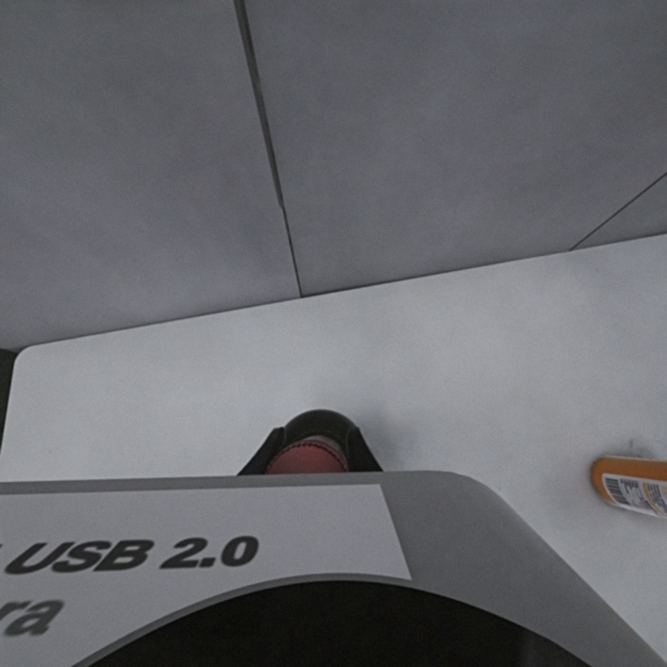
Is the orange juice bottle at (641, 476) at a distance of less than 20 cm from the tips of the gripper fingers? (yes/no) no
